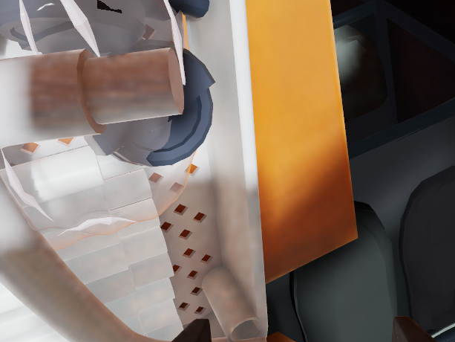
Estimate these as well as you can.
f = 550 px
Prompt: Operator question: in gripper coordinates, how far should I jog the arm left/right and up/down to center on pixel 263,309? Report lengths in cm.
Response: left: 1.6 cm, then down: 11.0 cm

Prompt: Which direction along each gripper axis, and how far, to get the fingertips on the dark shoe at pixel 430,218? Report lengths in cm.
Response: right: 11.0 cm, then down: 13.9 cm, then forward: 29.4 cm

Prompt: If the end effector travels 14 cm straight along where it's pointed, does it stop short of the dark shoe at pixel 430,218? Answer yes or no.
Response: yes

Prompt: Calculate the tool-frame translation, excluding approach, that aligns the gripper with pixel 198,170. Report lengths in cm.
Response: left: 4.7 cm, then down: 3.4 cm

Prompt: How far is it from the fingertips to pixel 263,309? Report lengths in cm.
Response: 18.4 cm

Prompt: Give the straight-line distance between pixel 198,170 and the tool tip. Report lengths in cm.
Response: 16.8 cm

